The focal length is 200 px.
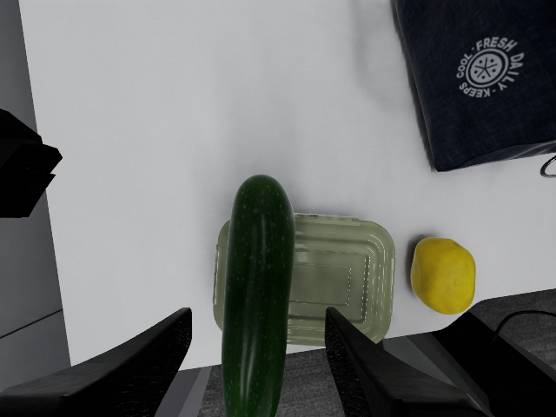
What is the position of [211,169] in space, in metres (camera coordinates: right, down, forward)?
(-0.072, -0.042, 0.215)

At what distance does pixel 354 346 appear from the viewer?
0.252 ft

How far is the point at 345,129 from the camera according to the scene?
215 mm

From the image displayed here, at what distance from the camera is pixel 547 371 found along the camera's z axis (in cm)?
41.3

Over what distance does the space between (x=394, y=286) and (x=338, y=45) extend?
266 millimetres

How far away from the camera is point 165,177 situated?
215mm

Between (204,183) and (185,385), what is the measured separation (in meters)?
0.565

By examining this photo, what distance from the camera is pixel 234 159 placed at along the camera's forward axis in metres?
0.215

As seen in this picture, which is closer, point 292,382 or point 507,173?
point 507,173

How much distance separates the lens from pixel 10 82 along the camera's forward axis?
0.253m

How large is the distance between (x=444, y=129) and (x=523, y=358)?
1.780 ft

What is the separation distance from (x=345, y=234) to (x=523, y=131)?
5.63 inches

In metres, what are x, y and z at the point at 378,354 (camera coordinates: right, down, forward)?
(0.036, 0.052, 0.071)

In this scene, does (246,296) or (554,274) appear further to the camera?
(554,274)

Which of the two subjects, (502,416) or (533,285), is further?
(502,416)

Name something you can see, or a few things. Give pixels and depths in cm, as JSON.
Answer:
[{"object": "yellow fruit", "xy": [433, 282], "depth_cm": 17.6}, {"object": "green cucumber", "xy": [267, 330], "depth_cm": 11.7}]

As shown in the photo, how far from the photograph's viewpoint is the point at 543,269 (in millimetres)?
213

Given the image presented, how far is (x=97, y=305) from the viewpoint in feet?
0.702
